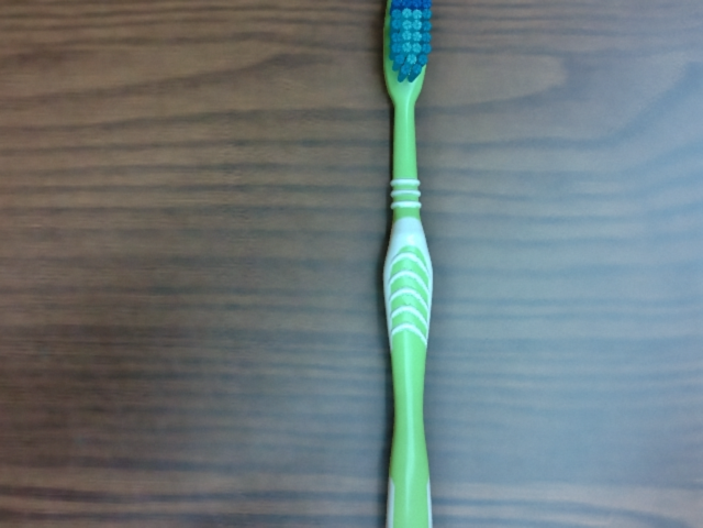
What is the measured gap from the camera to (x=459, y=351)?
239mm

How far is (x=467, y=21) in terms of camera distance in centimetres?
24.8

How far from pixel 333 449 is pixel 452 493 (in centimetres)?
3.5

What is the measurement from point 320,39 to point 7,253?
11.1 cm

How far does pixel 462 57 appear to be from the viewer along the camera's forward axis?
247 mm

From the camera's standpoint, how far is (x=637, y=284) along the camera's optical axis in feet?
0.785

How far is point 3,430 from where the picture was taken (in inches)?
9.45

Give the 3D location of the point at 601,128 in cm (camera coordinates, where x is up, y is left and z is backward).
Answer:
(3.9, -7.3, -24.4)

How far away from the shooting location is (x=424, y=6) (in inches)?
8.94

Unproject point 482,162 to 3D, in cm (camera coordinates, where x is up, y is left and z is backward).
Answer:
(3.0, -3.8, -24.4)

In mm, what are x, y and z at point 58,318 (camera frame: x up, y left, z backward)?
(-16, 85, -243)

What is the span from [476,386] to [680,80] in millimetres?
107

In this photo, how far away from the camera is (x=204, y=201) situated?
0.245 meters

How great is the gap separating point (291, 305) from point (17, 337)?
0.080m

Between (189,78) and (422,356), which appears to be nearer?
(422,356)

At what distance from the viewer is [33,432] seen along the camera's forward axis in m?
0.240

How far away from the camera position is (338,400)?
0.238m

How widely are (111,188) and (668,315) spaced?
16.5 centimetres

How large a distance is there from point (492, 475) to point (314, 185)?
0.097 meters
